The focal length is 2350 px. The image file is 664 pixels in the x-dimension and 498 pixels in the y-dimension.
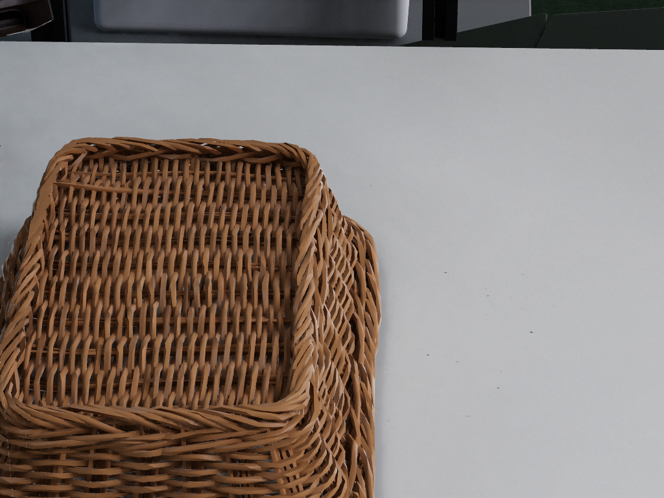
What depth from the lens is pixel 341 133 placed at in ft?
4.592

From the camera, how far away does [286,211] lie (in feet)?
3.961

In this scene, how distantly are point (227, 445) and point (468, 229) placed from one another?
299 mm

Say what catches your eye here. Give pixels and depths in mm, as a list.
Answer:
- basket [329,358]: 1128 mm

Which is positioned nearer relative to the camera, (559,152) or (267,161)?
(267,161)

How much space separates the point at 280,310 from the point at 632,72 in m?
0.415

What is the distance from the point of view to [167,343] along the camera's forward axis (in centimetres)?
110.6

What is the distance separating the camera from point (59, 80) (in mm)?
1457

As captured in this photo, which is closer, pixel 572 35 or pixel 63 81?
pixel 63 81

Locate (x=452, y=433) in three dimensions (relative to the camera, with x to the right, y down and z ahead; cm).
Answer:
(5.9, 9.0, 115.1)

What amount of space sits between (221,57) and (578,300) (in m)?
0.341

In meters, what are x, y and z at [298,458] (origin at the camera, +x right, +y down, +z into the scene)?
(-0.015, 0.095, 1.065)

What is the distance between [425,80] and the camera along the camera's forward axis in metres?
1.455

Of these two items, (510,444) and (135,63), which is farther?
(135,63)

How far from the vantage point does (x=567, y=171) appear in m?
1.361

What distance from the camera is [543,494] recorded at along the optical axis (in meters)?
1.111

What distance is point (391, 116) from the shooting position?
1.417 m

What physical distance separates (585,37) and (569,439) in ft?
3.027
